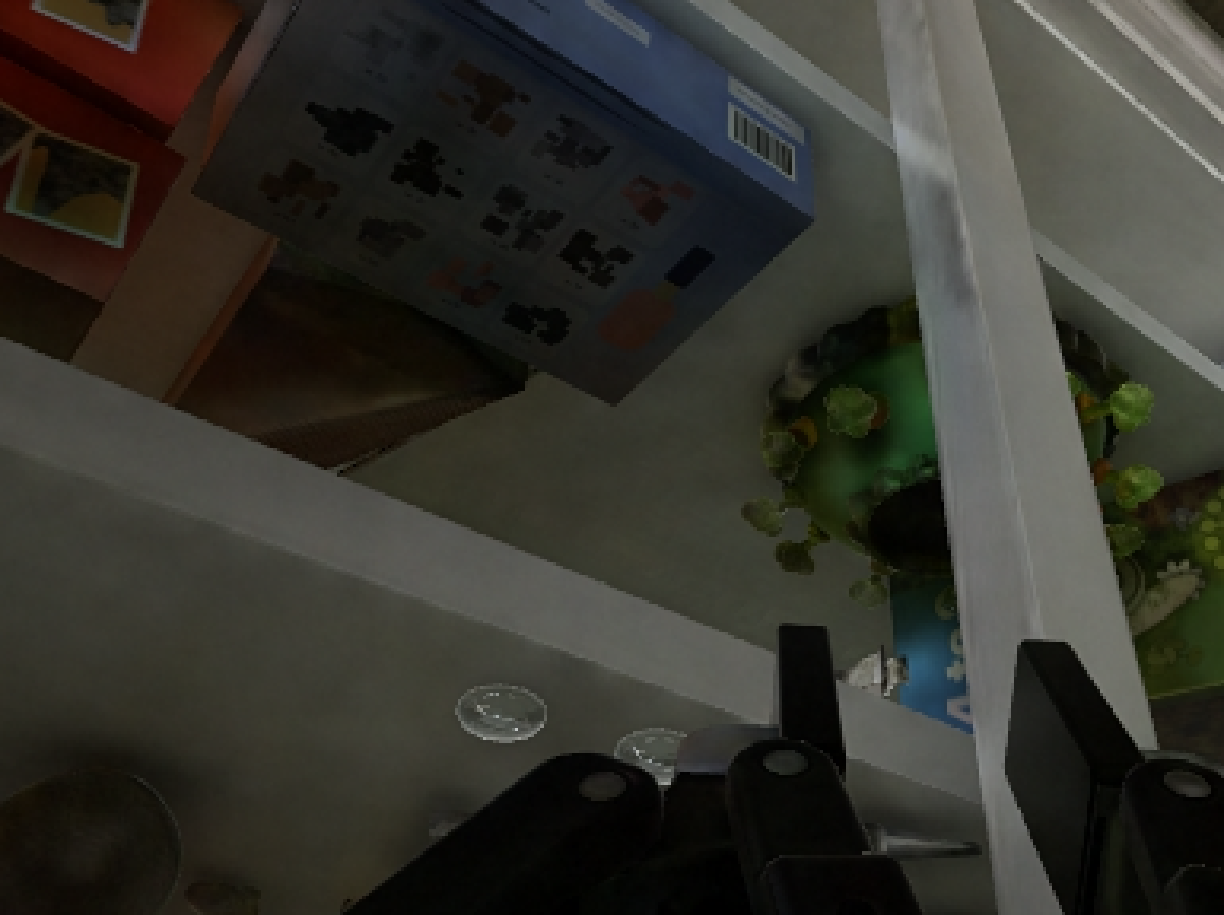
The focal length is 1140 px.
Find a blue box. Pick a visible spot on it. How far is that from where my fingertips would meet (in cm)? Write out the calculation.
Where the fingertips would meet: at (915, 693), depth ~ 16.5 cm
Blue box: at (364, 71), depth ~ 38.7 cm
Ahead = object depth - fingertip depth = 38.7 - 16.5 = 22.2 cm
Right of the fingertips ~ -16.0 cm
Down from the fingertips ~ -15.1 cm
Straight-line distance = sqrt(ahead**2 + right**2 + down**2) = sqrt(22.2**2 + (-16.0)**2 + (-15.1)**2) = 31.3 cm
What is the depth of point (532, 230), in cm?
44.0
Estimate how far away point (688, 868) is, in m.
0.110
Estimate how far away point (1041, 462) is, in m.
0.358
